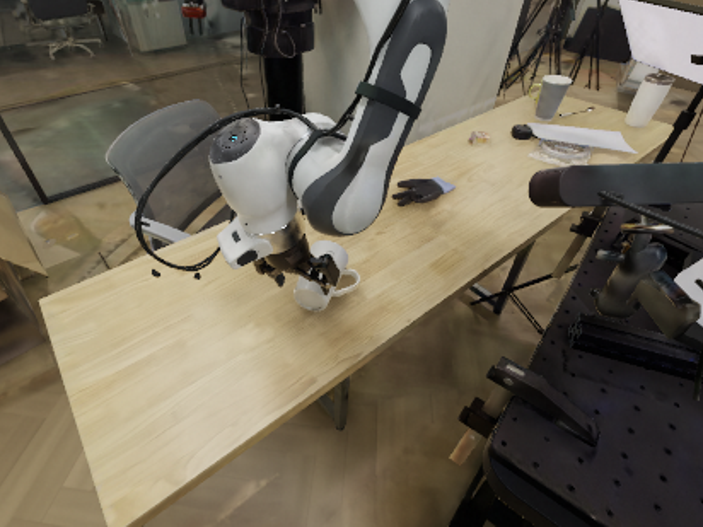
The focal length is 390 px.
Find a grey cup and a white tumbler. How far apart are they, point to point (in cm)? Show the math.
Grey cup: pixel (546, 104), depth ≈ 137.7 cm
White tumbler: pixel (647, 92), depth ≈ 129.5 cm
Gap across the image ≈ 28.6 cm
Depth gap = 137.7 - 129.5 = 8.2 cm
Distance = sqrt(gap across the image^2 + depth gap^2) = sqrt(28.6^2 + 8.2^2) = 29.8 cm
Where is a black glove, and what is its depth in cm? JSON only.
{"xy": [420, 195], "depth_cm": 105.1}
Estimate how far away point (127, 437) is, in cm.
59.1
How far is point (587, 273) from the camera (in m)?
0.542
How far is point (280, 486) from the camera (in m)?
1.150
